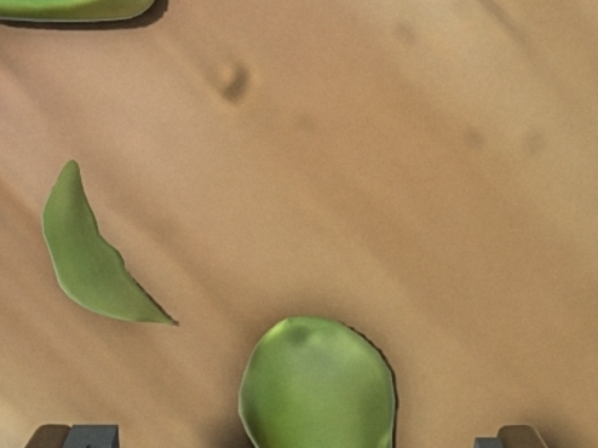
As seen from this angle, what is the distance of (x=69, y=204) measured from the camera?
0.429 ft

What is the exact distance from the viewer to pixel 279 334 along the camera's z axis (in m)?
0.130

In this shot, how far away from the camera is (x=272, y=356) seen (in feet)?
0.426

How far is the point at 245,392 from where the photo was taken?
0.133m

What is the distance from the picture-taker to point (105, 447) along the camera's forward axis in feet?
0.301

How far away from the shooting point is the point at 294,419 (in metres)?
0.130

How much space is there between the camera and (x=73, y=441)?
92mm

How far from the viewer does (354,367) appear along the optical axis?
130 millimetres

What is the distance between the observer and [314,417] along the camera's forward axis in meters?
0.129
